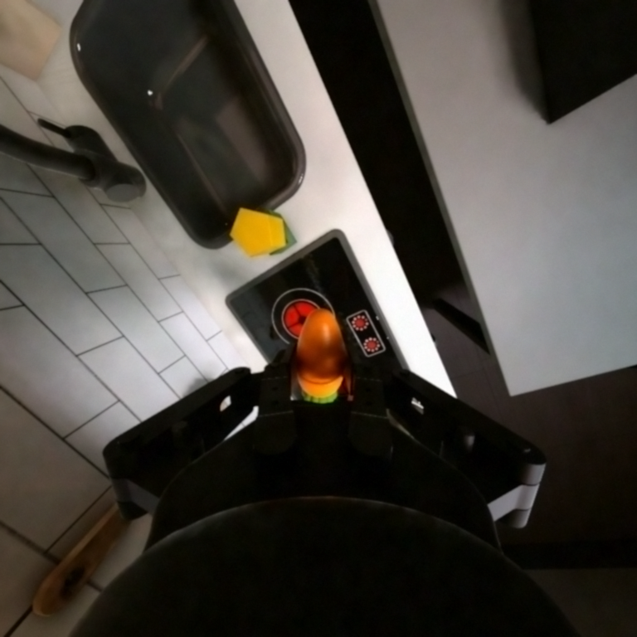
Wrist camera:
the faucet located at (x=21, y=145) or the orange carrot located at (x=322, y=338) farther away: The faucet.
point (x=347, y=120) depth value: 61.5 centimeters.
point (x=88, y=85) depth (from camera): 21.1 centimeters.
point-to-point distance the orange carrot located at (x=322, y=338)–the faucet located at (x=21, y=145): 28.5 centimeters.
Distance (point (x=523, y=442), the wooden spoon located at (x=89, y=554)): 23.0 centimeters.
